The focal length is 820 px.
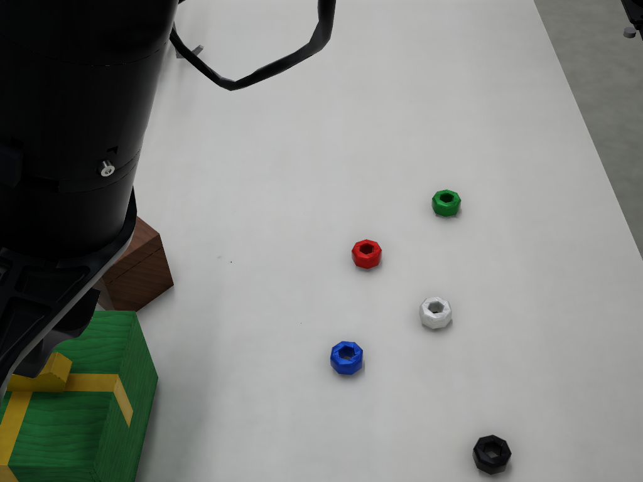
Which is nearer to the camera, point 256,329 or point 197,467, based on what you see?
point 197,467

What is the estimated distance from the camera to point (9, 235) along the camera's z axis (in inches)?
11.08

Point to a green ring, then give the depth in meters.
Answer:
(448,205), 0.541 meters

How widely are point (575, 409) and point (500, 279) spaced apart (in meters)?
0.10

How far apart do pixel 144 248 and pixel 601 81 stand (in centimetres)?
161.4

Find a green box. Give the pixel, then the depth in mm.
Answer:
(136,437), 430 mm

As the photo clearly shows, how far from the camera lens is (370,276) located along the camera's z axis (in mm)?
516

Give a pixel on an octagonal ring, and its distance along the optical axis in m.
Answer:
[437, 306], 0.489 m

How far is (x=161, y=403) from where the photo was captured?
1.508 ft

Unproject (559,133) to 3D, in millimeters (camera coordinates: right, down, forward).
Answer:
(174, -79, 601)

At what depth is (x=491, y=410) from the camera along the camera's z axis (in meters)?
0.45

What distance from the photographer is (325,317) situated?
1.626 feet

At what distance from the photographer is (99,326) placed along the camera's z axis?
42.0 cm

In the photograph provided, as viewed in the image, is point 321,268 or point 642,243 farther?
point 642,243

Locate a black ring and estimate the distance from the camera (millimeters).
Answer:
(484, 459), 415 millimeters

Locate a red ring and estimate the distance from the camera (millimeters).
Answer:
[368, 245], 521 millimeters

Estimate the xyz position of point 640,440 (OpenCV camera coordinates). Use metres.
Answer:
(0.167, 0.104, 0.429)

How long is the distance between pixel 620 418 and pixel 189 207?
1.004ft

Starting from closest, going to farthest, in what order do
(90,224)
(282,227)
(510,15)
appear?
(90,224), (282,227), (510,15)

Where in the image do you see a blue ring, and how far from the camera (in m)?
(348, 350), 0.468 m

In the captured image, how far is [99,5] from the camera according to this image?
8.41 inches

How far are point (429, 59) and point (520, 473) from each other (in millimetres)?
369

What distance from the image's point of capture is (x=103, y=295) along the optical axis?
1.606 ft
